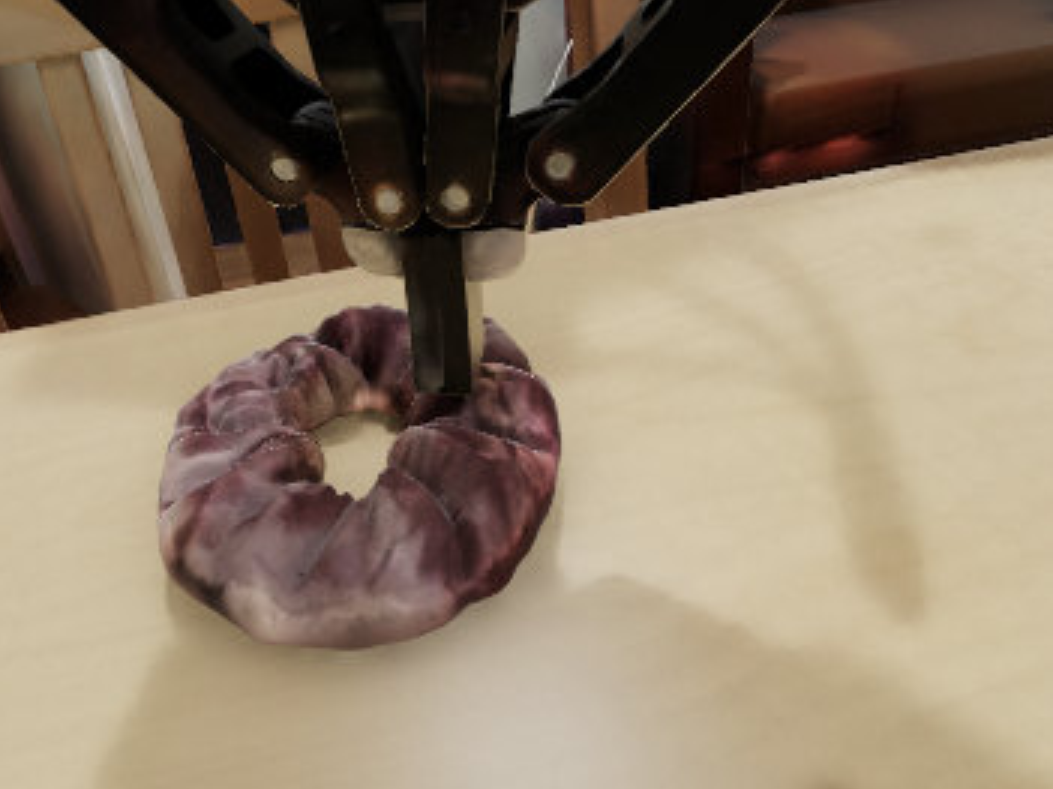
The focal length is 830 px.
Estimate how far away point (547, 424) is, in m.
0.19
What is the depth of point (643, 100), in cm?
13.0
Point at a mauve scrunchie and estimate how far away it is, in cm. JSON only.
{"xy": [313, 550], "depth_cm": 16.6}
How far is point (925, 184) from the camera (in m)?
0.31
